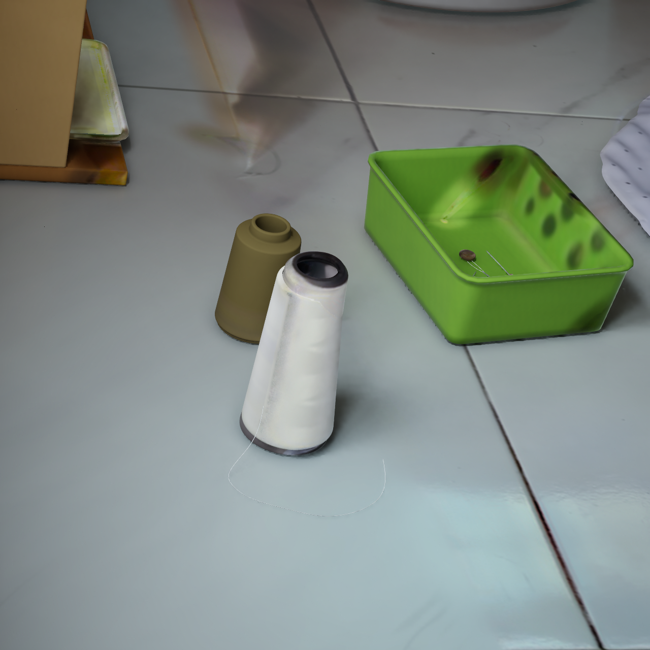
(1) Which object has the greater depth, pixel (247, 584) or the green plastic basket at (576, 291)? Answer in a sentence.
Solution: The farther one is the green plastic basket at (576, 291).
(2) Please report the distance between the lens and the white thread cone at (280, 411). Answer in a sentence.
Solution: I'd say 1.034 metres.
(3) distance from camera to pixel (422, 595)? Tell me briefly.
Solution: Somewhere near 0.978 metres.
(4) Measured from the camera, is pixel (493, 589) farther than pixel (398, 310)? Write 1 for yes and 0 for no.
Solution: 0
